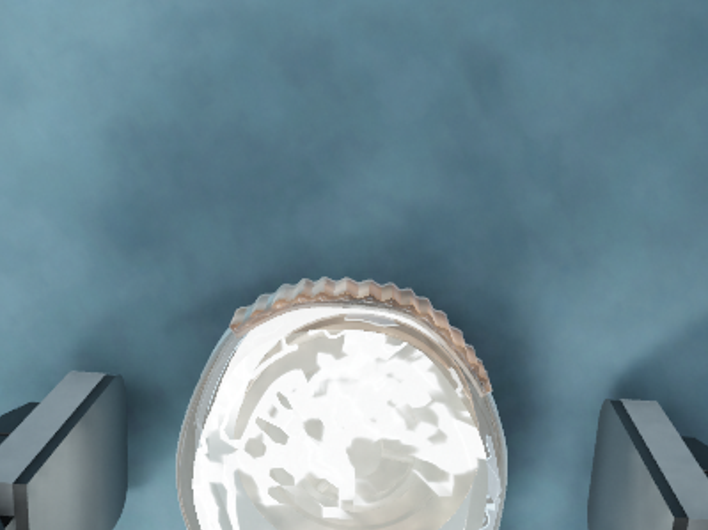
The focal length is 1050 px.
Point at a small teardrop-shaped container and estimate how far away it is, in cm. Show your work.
Position in the image: (375, 440)
Edges: (176, 478), (507, 478)
Apparent size = 507 − 176 = 331 px
Physical size ≈ 4.4 cm
Depth = focal length × physical size / apparent size = 1050 × 4.4 / 331 = 14.0 cm
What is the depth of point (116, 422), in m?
0.146
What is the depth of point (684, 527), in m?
0.113
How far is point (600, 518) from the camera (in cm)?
14.5
